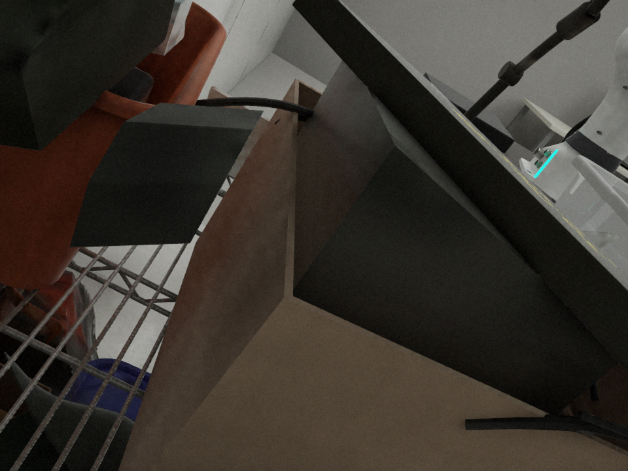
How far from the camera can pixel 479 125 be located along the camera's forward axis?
172.7 cm

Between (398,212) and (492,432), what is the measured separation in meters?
0.100

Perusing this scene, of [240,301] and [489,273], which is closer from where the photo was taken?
[489,273]

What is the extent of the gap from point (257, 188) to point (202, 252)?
12.9 cm

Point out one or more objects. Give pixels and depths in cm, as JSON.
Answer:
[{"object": "dark grey box", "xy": [142, 183], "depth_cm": 15.9}, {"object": "black box", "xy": [517, 199], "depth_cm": 23.4}, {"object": "black cable", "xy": [303, 109], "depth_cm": 38.3}]

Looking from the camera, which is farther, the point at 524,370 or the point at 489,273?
the point at 524,370

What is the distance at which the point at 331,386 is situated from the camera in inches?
8.65

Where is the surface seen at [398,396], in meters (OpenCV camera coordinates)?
(0.034, 0.065, 0.221)

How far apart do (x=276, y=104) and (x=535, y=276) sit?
0.735 ft

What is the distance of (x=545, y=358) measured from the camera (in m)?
0.244

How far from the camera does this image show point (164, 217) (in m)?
0.176

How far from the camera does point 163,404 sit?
0.304 meters

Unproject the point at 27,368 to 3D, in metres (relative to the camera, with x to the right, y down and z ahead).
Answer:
(-0.475, 0.221, 0.892)

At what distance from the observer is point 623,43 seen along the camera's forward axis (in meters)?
1.090

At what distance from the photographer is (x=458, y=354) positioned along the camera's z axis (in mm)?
248

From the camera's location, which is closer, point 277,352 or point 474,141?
point 277,352

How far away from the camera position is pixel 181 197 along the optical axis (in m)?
0.170

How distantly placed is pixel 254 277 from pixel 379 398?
77 millimetres
